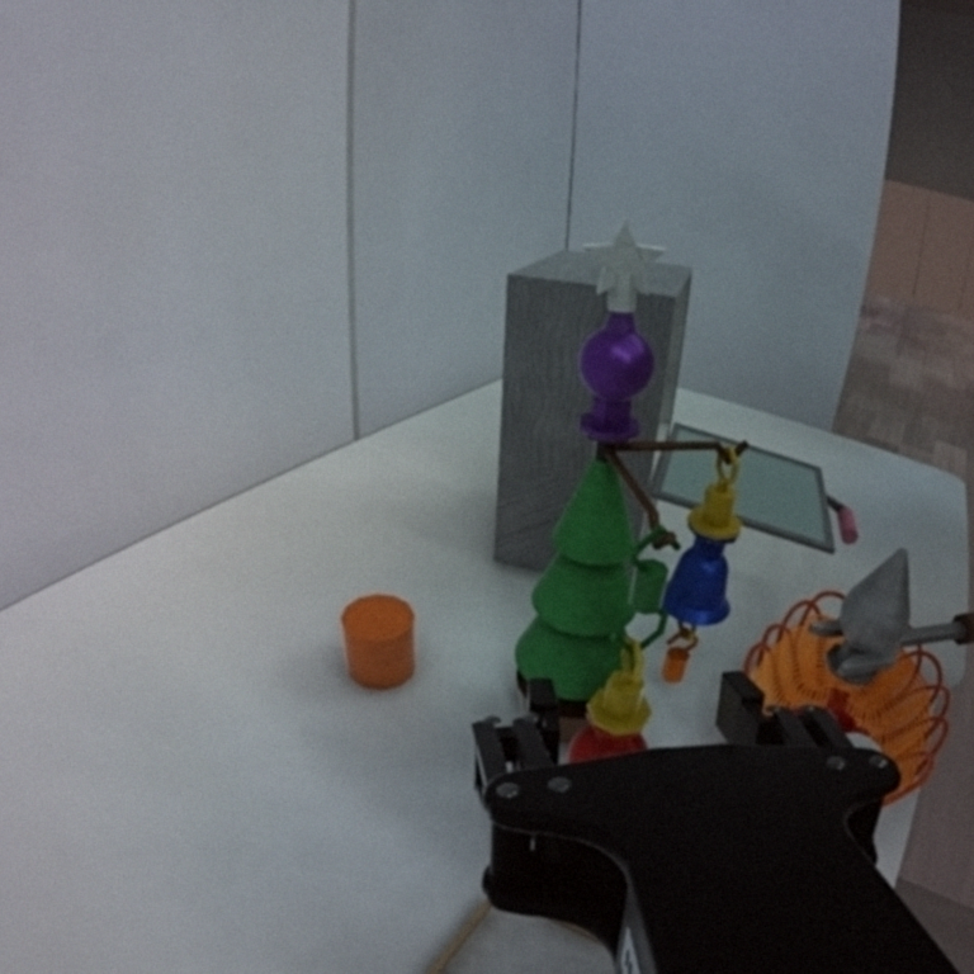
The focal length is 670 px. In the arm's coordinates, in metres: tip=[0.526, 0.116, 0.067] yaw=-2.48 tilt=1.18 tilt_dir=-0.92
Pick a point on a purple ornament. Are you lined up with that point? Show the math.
Purple ornament: at (625, 364)
Going straight down, the gripper lands at: (573, 914)
Gap right in the image ≈ 0.006 m
Gap up in the image ≈ 0.115 m
Image right, in the arm's axes = (cos(yaw), sin(yaw)) = (cos(-2.48), sin(-2.48)) = (-0.789, -0.614)
Image up, in the arm's axes = (-sin(yaw), cos(yaw)) = (0.614, -0.789)
Move = gap right × image right + gap up × image up = 0.006 × (-0.789, -0.614) + 0.115 × (0.614, -0.789) = (0.066, -0.094) m
Target = tip + move = (0.526, 0.116) + (0.066, -0.094) = (0.592, 0.022) m
Distance to move = √(0.066² + (-0.094)²) = 0.115 m
Lined up (within 0.02 m)? 0.115 ≥ 0.02, so no
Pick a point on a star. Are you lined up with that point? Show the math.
Star: at (624, 278)
Going straight down, the gripper lands at: (573, 914)
Gap right in the image ≈ 0.004 m
Gap up in the image ≈ 0.124 m
Image right, in the arm's axes = (cos(yaw), sin(yaw)) = (cos(-2.48), sin(-2.48)) = (-0.789, -0.614)
Image up, in the arm's axes = (-sin(yaw), cos(yaw)) = (0.614, -0.789)
Move = gap right × image right + gap up × image up = 0.004 × (-0.789, -0.614) + 0.124 × (0.614, -0.789) = (0.073, -0.100) m
Target = tip + move = (0.526, 0.116) + (0.073, -0.100) = (0.599, 0.016) m
Distance to move = √(0.073² + (-0.100)²) = 0.124 m
Lined up (within 0.02 m)? 0.124 ≥ 0.02, so no
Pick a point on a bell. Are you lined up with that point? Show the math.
Bell: at (684, 603)
Going straight down, the gripper lands at: (573, 914)
Gap right in the image ≈ 0.057 m
Gap up in the image ≈ 0.129 m
Image right, in the arm's axes = (cos(yaw), sin(yaw)) = (cos(-2.48), sin(-2.48)) = (-0.789, -0.614)
Image up, in the arm's axes = (-sin(yaw), cos(yaw)) = (0.614, -0.789)
Move = gap right × image right + gap up × image up = 0.057 × (-0.789, -0.614) + 0.129 × (0.614, -0.789) = (0.034, -0.137) m
Target = tip + move = (0.526, 0.116) + (0.034, -0.137) = (0.560, -0.021) m
Distance to move = √(0.034² + (-0.137)²) = 0.141 m
Lined up (within 0.02 m)? 0.141 ≥ 0.02, so no
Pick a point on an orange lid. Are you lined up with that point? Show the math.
Orange lid: at (386, 632)
Going straight down, the gripper lands at: (573, 914)
Gap right in the image ≈ -0.100 m
Gap up in the image ≈ 0.149 m
Image right, in the arm's axes = (cos(yaw), sin(yaw)) = (cos(-2.48), sin(-2.48)) = (-0.789, -0.614)
Image up, in the arm's axes = (-sin(yaw), cos(yaw)) = (0.614, -0.789)
Move = gap right × image right + gap up × image up = -0.100 × (-0.789, -0.614) + 0.149 × (0.614, -0.789) = (0.170, -0.056) m
Target = tip + move = (0.526, 0.116) + (0.170, -0.056) = (0.696, 0.060) m
Distance to move = √(0.170² + (-0.056)²) = 0.179 m
Lined up (within 0.02 m)? 0.179 ≥ 0.02, so no
